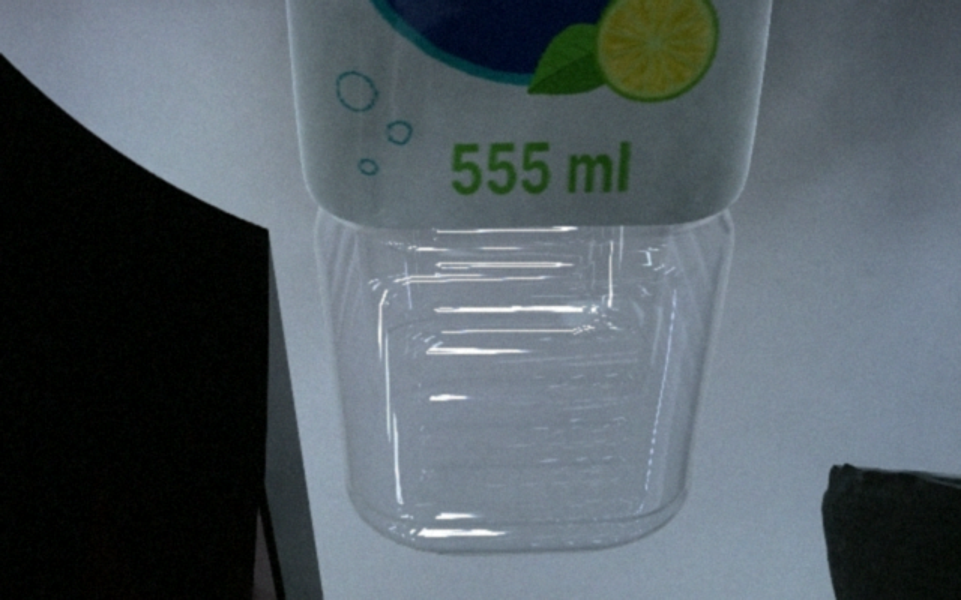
viewer distance to point x=505, y=111 (cm):
11
end effector lateral offset to point x=610, y=14 (cm; use signs: + is left):
-1
left or right from the gripper to point x=736, y=65:
right
